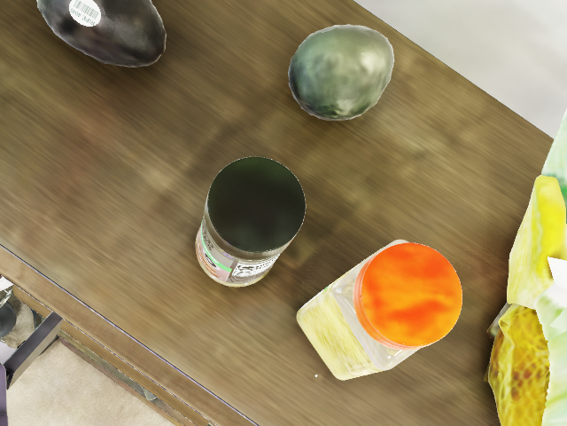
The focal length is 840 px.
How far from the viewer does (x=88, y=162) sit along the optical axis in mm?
574

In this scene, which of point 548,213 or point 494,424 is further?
point 494,424

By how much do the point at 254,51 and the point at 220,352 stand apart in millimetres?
217

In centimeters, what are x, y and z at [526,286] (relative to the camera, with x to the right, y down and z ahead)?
(15.8, 4.8, 55.0)

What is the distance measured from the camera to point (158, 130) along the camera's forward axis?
1.925 ft

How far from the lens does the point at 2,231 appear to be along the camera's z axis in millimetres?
554

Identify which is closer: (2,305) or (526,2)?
(526,2)

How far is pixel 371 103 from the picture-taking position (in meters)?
0.574

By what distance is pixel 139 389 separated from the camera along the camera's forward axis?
5.108ft

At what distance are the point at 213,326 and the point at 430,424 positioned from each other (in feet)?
0.524

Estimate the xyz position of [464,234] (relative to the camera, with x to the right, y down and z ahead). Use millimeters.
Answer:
(129, 15, 603)

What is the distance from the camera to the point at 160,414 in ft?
6.197

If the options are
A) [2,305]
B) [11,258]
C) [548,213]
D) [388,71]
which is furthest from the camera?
[2,305]

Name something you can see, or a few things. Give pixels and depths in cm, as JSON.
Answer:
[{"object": "avocado", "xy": [330, 86], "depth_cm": 55.3}, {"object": "spice jar", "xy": [214, 257], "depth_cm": 51.2}]

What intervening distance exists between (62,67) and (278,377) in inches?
10.21

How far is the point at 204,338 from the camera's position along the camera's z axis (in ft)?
1.827

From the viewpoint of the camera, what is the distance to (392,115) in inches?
24.28

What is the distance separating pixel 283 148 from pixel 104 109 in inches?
5.03
